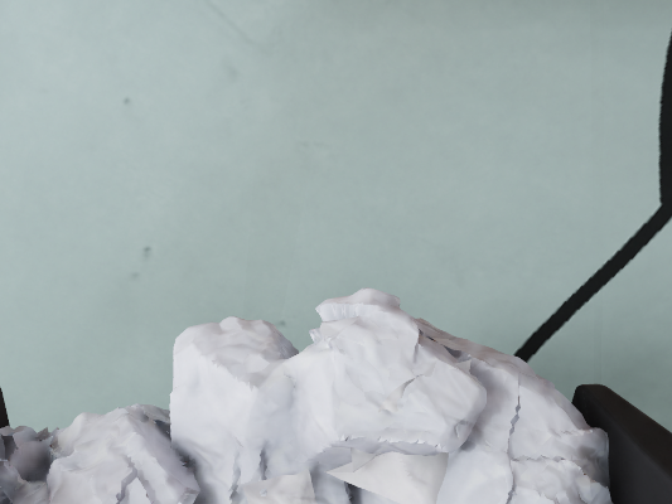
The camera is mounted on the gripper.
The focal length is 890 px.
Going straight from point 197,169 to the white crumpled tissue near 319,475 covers 7.2cm.
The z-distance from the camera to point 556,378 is 17.5cm.
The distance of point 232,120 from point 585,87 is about 5.7cm.
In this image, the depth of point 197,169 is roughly 15.1cm.
